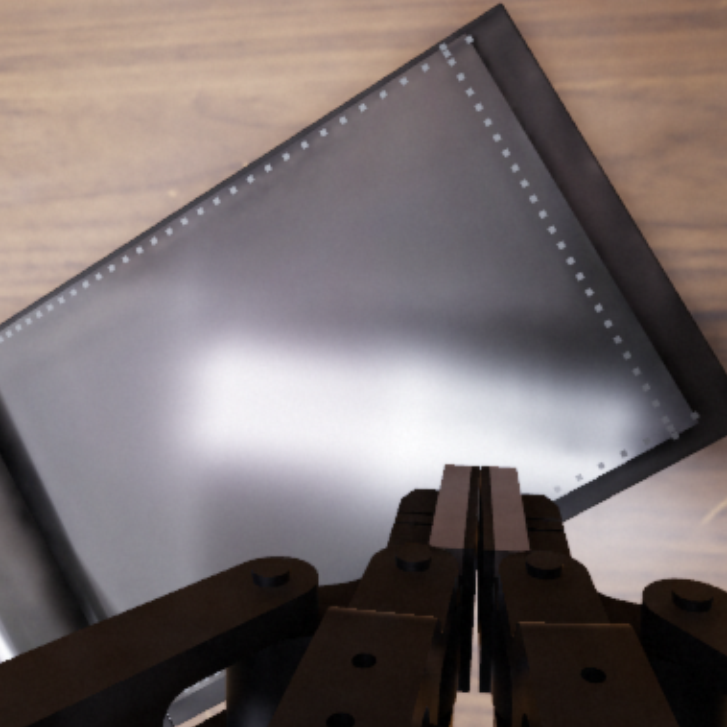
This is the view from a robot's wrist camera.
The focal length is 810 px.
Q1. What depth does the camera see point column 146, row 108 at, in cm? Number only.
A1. 22.5

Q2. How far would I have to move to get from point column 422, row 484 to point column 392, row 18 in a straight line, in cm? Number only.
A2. 12.2

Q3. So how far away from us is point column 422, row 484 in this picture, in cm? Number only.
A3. 21.2

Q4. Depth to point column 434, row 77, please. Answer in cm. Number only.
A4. 19.8

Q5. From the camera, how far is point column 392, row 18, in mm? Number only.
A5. 205

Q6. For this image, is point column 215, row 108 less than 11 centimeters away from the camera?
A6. Nope

